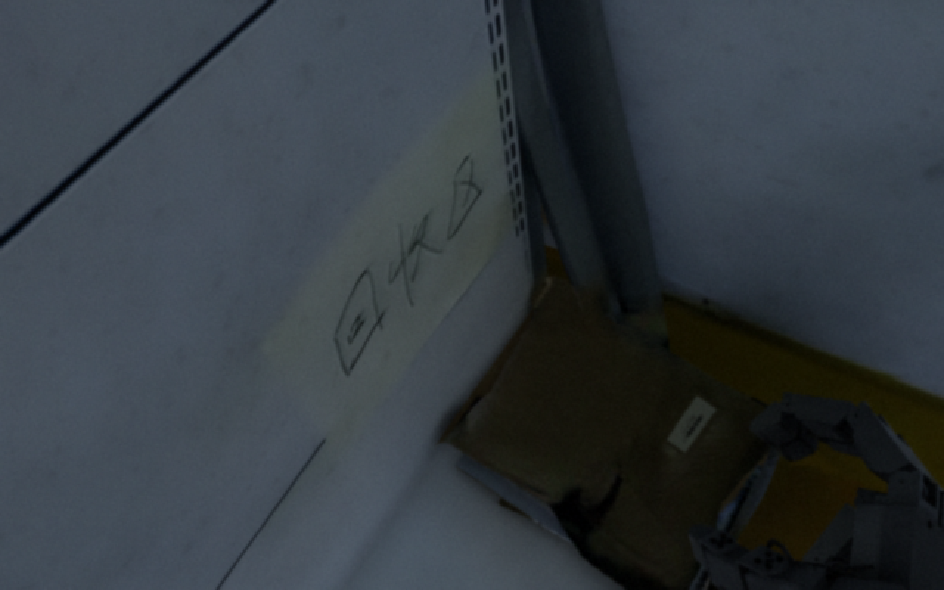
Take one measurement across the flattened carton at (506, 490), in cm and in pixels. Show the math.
True span ≈ 12.5 cm
Endpoints: (460, 458), (564, 530)
Span in the image = √((564 - 460)² + (530 - 458)²) = 126 px
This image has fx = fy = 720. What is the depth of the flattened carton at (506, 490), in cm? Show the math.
Depth = focal length × true span / span in the image = 720 × 12.5 / 126 = 71.4 cm
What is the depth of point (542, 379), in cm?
75.6
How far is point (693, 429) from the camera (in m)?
0.71
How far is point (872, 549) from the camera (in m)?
0.41
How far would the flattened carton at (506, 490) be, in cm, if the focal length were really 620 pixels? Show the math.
Depth = focal length × true span / span in the image = 620 × 12.5 / 126 = 61.5 cm
